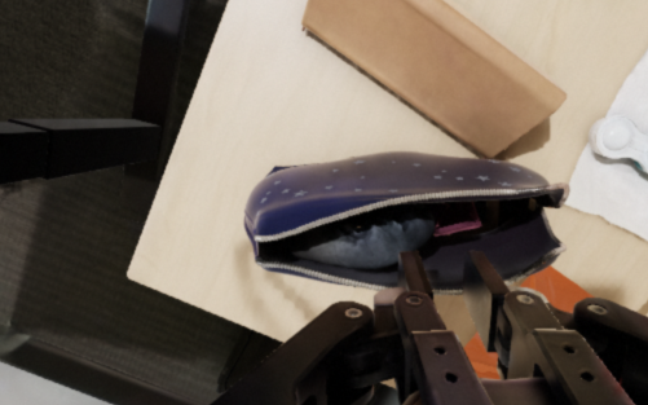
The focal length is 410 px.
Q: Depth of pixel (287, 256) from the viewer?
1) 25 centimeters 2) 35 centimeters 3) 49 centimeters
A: 1) 25 centimeters
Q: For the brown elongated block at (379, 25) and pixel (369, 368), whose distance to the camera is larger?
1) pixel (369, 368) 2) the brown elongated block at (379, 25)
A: 2) the brown elongated block at (379, 25)
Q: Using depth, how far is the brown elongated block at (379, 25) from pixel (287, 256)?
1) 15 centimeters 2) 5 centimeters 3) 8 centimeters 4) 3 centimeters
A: 1) 15 centimeters
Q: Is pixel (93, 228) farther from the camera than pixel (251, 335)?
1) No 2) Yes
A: 2) Yes
